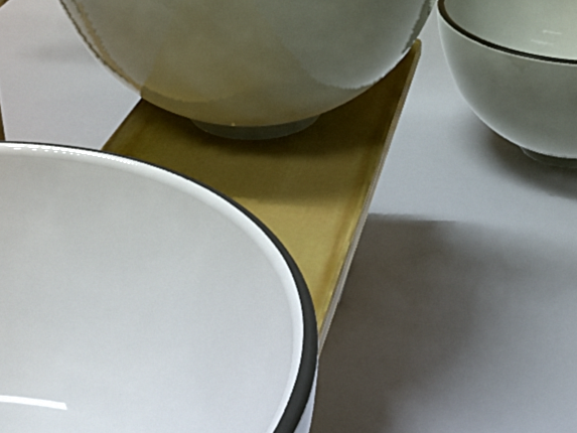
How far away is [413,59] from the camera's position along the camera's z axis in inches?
15.58

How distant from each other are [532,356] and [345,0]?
0.15 m

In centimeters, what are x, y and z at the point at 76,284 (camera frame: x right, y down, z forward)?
(-3.7, 1.2, 21.3)

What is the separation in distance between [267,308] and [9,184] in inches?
2.26

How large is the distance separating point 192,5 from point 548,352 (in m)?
0.17

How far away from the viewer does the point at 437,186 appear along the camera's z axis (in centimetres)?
47.9

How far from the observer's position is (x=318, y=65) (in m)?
0.30

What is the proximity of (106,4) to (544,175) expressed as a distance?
0.24m

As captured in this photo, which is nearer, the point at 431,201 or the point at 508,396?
the point at 508,396

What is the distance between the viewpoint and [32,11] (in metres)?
0.65

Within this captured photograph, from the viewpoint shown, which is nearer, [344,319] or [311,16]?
[311,16]

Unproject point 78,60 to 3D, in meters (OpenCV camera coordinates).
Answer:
(-0.103, -0.076, 0.593)

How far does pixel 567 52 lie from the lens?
0.53 m

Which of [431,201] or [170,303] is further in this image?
[431,201]

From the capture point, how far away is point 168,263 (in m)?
0.20

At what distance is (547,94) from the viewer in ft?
1.44

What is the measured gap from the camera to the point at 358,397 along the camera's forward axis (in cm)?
37.0
